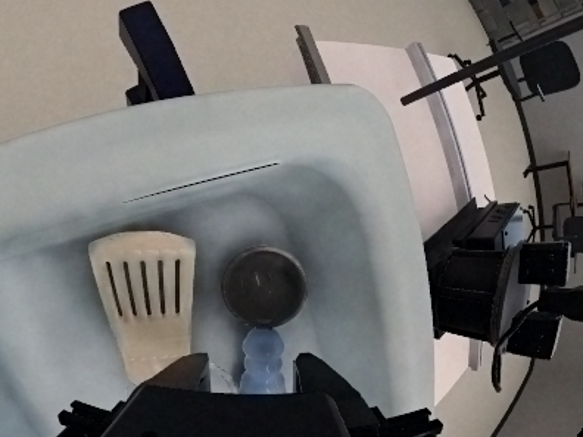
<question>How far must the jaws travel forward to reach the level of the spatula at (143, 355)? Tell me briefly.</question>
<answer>Around 0.017 meters to go.</answer>
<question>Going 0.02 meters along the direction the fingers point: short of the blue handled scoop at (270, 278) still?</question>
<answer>Yep.</answer>
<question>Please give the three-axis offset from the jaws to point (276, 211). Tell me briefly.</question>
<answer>0.011 meters to the right, 0.068 meters up and 0.038 meters forward in the gripper frame.</answer>
